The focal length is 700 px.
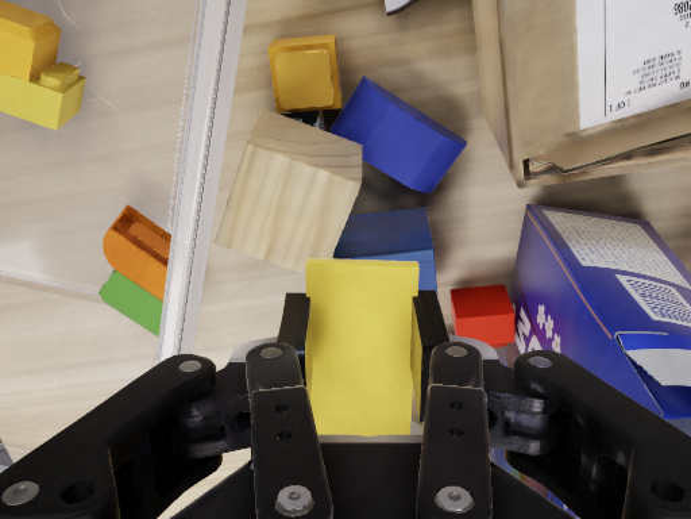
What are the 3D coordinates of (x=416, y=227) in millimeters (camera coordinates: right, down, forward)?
(37, -17, 366)

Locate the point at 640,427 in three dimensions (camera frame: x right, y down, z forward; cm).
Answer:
(5.6, 3.2, 13.3)

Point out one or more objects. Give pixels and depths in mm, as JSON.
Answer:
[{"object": "wooden block", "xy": [305, 195], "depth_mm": 298}, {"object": "amber block", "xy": [290, 61], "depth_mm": 329}, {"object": "dark blue toy block", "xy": [412, 134], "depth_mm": 344}, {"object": "red block", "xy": [470, 306], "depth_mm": 394}]

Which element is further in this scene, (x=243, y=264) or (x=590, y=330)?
(x=243, y=264)

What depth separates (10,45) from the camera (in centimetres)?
31.8

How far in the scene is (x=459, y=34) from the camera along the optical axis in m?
0.34

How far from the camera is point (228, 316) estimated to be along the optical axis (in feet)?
1.40

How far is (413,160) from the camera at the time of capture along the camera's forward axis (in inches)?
13.79

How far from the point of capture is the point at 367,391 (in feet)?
0.69

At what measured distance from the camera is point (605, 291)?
29.5cm

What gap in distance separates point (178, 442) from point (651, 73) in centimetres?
21.7

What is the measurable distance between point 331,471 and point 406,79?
0.874 feet

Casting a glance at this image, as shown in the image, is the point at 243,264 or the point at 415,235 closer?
the point at 415,235

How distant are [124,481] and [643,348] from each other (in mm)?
194

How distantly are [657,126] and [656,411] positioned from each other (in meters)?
0.11

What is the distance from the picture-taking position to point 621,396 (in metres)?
0.14

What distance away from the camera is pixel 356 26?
34.4cm

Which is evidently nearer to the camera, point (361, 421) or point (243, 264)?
point (361, 421)
